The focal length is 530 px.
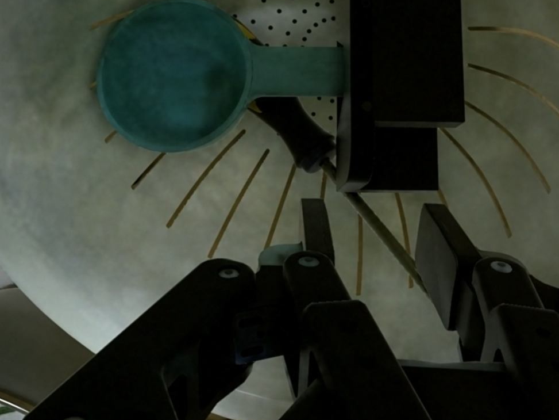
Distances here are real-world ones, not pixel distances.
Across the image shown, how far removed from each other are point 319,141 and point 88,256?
0.388ft

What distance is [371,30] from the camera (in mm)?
210

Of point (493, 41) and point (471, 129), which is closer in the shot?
point (493, 41)

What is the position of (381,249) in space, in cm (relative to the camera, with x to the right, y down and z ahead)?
(5.8, 2.3, 30.3)

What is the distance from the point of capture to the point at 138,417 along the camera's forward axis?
0.081 m

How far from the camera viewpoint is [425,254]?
0.161 meters

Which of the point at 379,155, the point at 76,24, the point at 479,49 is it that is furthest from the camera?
the point at 479,49

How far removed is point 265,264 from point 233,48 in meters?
0.151

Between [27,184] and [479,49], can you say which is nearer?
[27,184]

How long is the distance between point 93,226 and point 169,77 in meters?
0.083

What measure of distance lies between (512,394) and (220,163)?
0.247m

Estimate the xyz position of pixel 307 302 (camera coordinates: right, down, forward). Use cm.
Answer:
(0.6, 1.9, 10.7)

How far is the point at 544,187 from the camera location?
233 mm

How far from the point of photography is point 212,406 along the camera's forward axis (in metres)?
0.115

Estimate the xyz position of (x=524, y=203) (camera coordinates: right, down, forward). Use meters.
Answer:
(0.112, -0.003, 0.245)

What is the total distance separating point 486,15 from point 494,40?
1.3 cm

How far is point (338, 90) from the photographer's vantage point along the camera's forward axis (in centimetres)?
22.8

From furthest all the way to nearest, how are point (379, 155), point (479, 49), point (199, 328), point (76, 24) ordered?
point (479, 49), point (379, 155), point (76, 24), point (199, 328)

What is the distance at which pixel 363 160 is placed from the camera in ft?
0.682

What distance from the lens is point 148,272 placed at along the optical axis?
0.265 metres

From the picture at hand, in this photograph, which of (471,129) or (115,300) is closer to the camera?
(115,300)

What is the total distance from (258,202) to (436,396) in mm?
241

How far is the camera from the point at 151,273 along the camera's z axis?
0.874 feet
